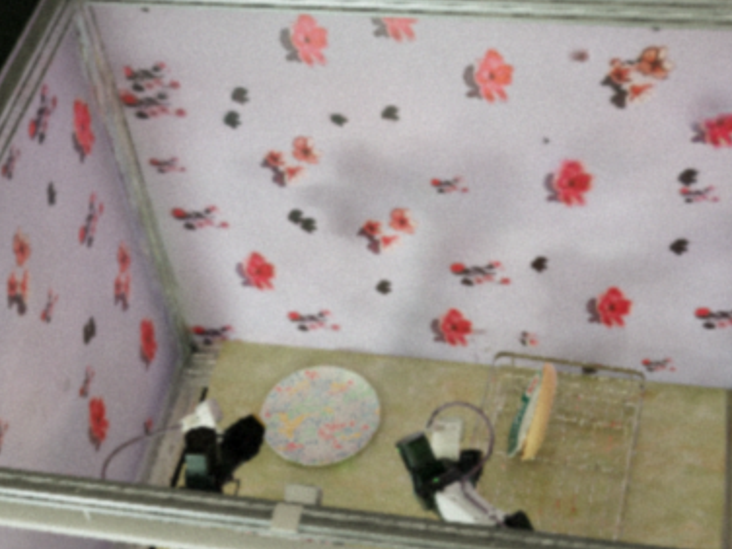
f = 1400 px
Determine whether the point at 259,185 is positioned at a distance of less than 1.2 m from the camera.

no

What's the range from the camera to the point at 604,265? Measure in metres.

about 2.69 m

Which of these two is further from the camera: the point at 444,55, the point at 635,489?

the point at 635,489

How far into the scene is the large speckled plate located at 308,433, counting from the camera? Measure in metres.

about 2.90 m

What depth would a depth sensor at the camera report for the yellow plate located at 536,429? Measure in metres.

about 2.66 m

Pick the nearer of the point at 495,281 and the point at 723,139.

the point at 723,139

